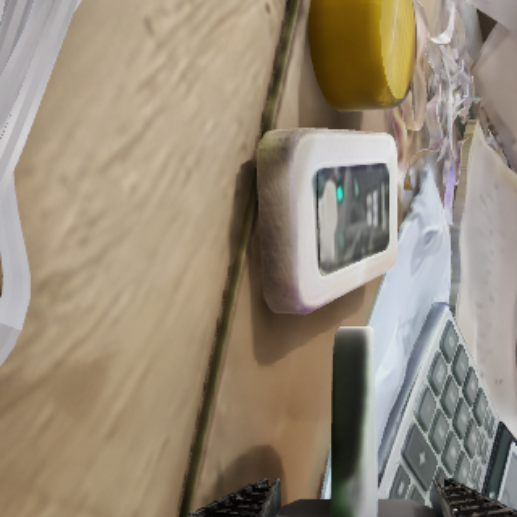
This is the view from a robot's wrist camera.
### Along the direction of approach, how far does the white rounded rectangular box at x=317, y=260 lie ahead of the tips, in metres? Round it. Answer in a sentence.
Along the gripper's pointing direction, the white rounded rectangular box at x=317, y=260 lies ahead of the fingertips by 0.06m.

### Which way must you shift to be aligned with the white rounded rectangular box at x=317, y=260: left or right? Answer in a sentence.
To line up with the white rounded rectangular box at x=317, y=260, the gripper must shift left.

